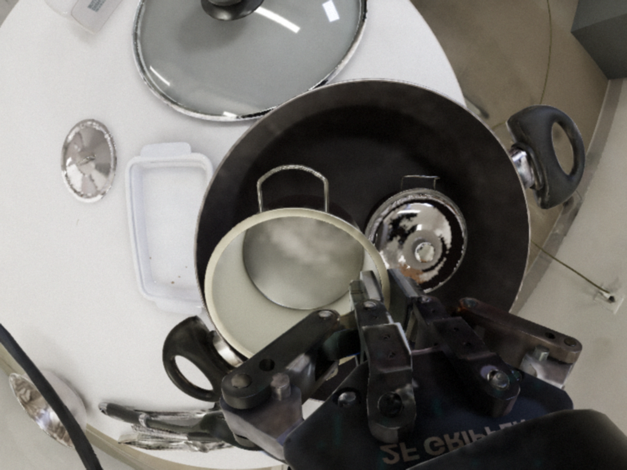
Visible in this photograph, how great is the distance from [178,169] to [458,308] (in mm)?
272

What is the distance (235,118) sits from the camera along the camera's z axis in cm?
25.3

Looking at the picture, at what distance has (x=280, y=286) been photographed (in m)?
0.22

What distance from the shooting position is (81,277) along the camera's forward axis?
0.31 metres

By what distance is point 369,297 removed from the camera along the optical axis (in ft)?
0.43

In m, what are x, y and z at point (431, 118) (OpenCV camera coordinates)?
(0.093, -0.092, 0.210)

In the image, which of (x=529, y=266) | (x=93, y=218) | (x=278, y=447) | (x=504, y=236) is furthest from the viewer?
(x=529, y=266)

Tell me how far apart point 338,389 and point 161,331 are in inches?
13.04

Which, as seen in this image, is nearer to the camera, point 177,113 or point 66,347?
point 177,113

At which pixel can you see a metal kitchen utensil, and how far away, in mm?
[202,446], 371 mm

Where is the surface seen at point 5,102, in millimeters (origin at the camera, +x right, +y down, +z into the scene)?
(-470, -202, 242)

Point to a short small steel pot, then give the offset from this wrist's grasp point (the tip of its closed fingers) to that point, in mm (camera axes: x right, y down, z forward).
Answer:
(402,192), offset (37, -64, 74)

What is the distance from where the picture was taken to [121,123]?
26.2cm

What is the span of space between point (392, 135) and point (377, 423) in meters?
0.25

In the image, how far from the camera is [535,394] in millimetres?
61

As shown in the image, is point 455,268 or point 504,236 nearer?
point 504,236

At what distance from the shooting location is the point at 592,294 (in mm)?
709

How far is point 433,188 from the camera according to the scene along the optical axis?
0.25m

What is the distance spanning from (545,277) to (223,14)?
135.4 cm

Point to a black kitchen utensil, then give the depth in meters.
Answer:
[124,414], 0.352 meters
